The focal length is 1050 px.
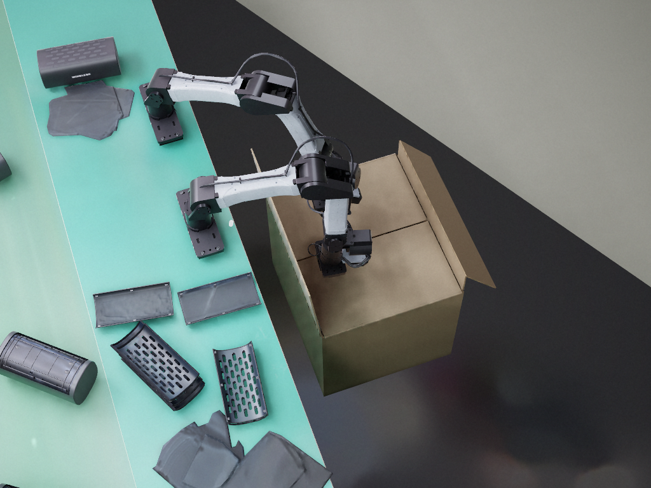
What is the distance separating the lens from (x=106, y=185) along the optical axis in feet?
8.723

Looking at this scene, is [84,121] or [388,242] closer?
[84,121]

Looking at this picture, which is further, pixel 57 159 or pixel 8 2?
pixel 8 2

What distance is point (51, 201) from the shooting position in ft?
8.649

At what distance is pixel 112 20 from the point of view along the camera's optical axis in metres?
2.944

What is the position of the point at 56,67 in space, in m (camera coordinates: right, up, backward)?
(-0.703, 0.462, -2.753)

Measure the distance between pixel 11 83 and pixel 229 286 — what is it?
880 millimetres

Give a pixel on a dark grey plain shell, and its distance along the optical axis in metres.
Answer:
[195,311], 2.469 metres

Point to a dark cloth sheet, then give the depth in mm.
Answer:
[182, 454], 2290 mm

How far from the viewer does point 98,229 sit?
2.593 m

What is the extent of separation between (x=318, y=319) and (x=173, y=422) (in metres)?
0.615

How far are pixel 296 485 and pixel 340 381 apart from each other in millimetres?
850

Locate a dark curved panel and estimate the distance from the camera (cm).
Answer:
(135, 298), 248.4 cm

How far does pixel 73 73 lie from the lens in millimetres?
2769

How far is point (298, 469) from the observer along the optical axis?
2267 mm

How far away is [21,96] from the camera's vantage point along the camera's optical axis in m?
2.810

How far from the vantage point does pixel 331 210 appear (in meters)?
2.538

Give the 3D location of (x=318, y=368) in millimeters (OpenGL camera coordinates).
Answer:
(-21, -364, -3073)

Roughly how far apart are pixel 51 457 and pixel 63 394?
0.137 metres
